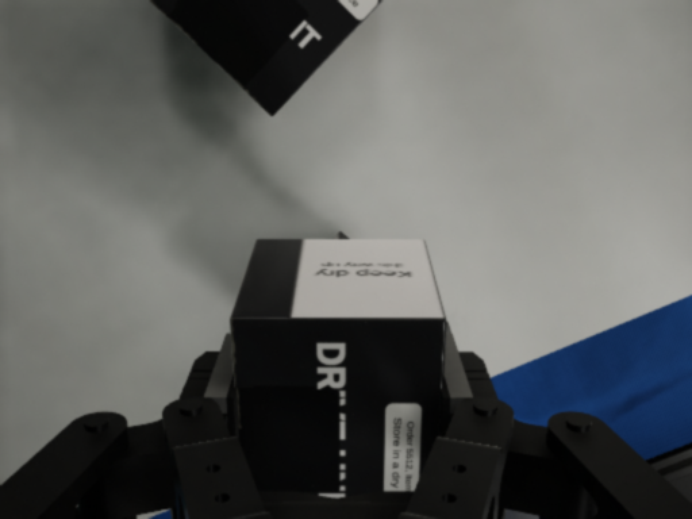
Prompt: What is the distance between the camera and point (189, 277) in cm? Digits only.
Response: 31.7

Prompt: quick q: point (621, 400) under 20 cm from the cam?
Response: No.

Prompt: So which is further, point (384, 479) or point (11, 331)?
Response: point (11, 331)

Prompt: What distance is point (430, 492) from the camera at in cm? Digits only.
Response: 13.9

Prompt: What depth does the camera see point (185, 47) at in cm? Digits only.
Response: 28.6

Prompt: Give me the range from the camera to point (375, 76). (in cm) Digits only.
Response: 29.0

